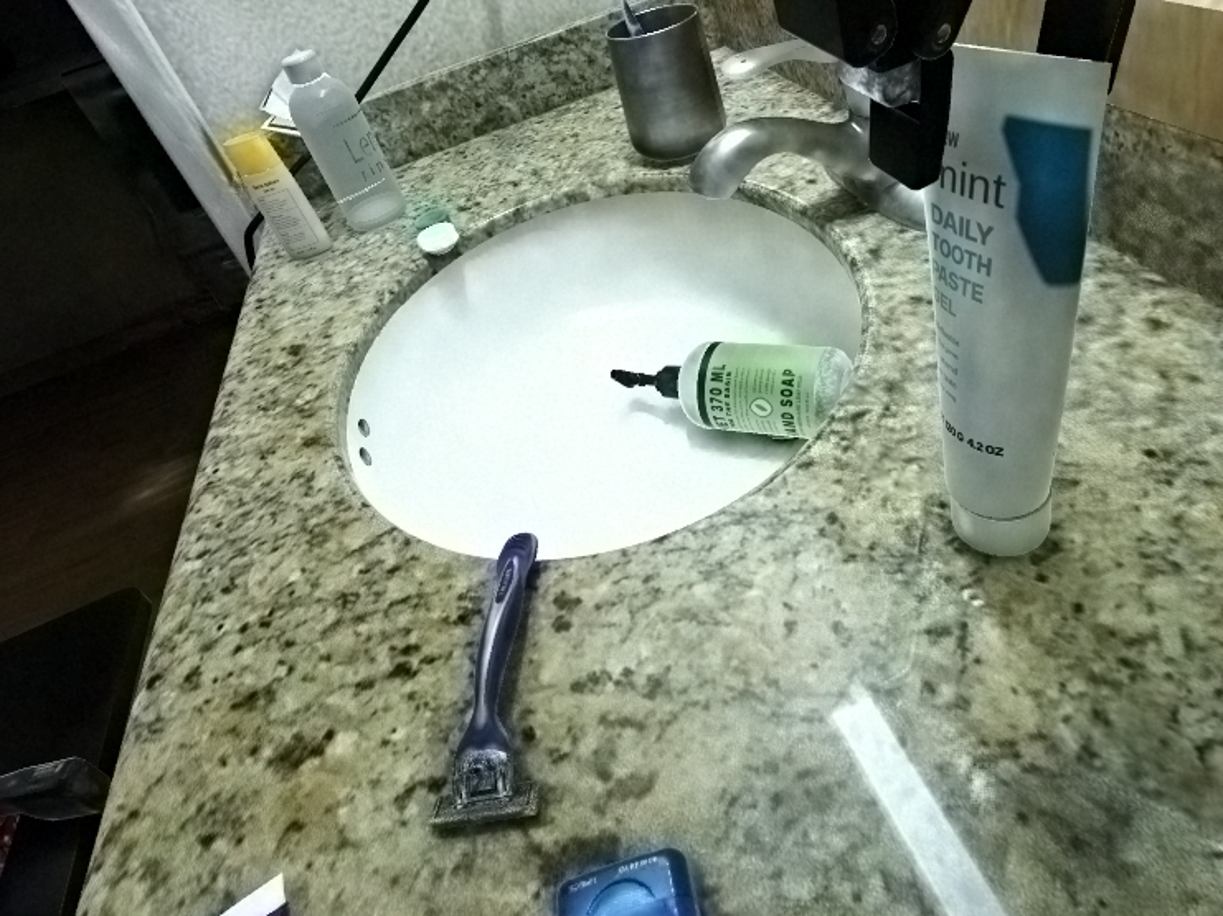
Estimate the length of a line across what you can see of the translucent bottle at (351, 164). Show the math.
Real size ≈ 13.6 cm
Edges: (310, 81), (382, 225)
Apparent size = √((382 - 310)² + (225 - 81)²) = 161 px
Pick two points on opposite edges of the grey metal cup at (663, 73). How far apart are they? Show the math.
Real size ≈ 13.3 cm
Edges: (648, 10), (685, 158)
Apparent size = √((685 - 648)² + (158 - 10)²) = 153 px
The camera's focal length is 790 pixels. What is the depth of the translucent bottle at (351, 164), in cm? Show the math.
Distance = focal length · real size / apparent size = 790 · 13.6 / 161 = 66.7 cm
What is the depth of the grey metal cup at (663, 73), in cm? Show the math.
Distance = focal length · real size / apparent size = 790 · 13.3 / 153 = 68.7 cm
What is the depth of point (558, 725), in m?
0.301
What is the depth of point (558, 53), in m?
0.868
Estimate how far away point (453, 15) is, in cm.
83.6
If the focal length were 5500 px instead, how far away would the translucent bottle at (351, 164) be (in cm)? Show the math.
Distance = focal length · real size / apparent size = 5500 · 13.6 / 161 = 464.6 cm
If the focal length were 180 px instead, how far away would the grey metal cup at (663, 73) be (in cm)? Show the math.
Distance = focal length · real size / apparent size = 180 · 13.3 / 153 = 15.6 cm
